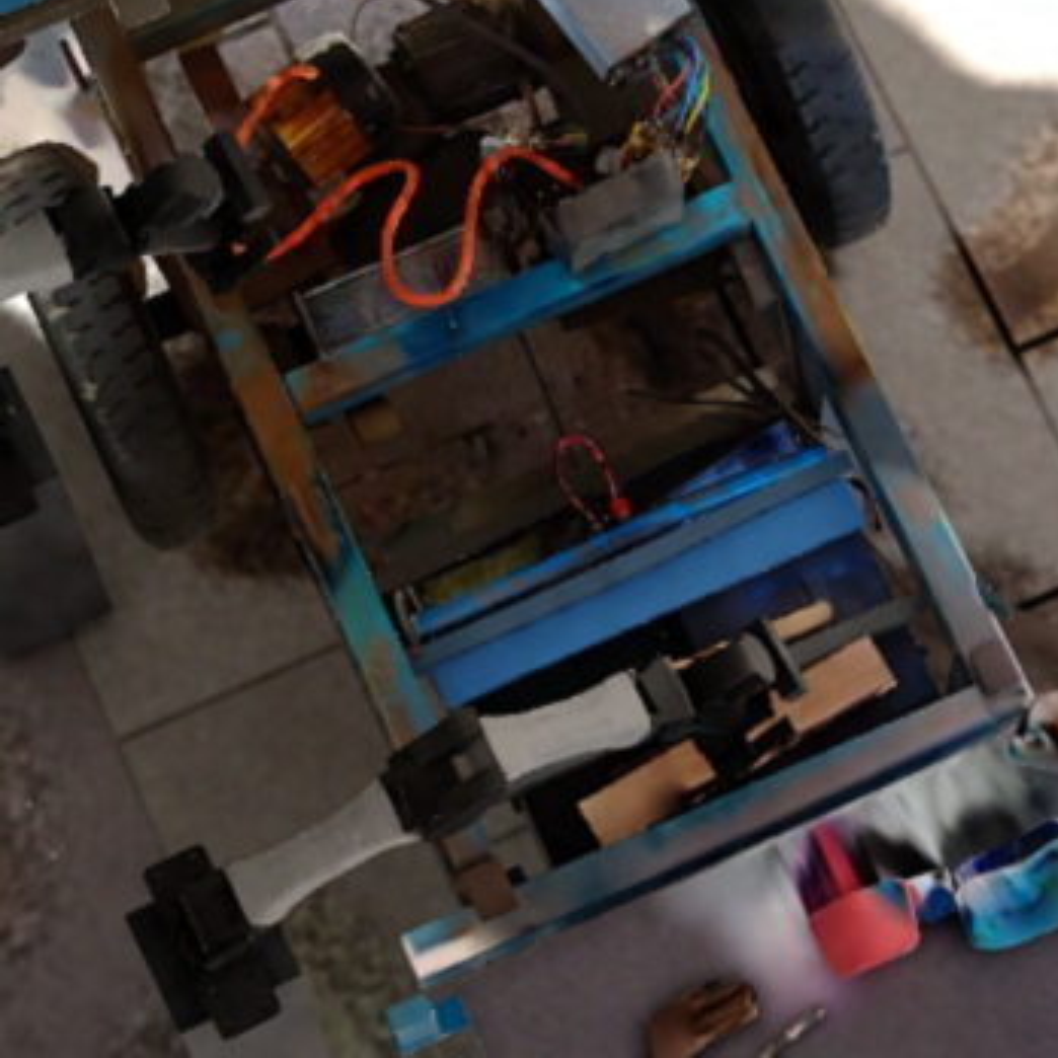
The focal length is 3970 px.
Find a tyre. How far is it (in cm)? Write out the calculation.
Pixel: (110, 375)
Edge pixels: (85, 428), (179, 386)
Size in pixels = √((179 − 85)² + (428 − 386)²) = 103 px
Actual size ≈ 11.5 cm
Depth = focal length × actual size ÷ size in pixels = 3970 × 11.5 ÷ 103 = 443.3 cm
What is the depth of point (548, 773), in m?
4.30
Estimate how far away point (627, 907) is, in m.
4.05
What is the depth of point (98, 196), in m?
3.92
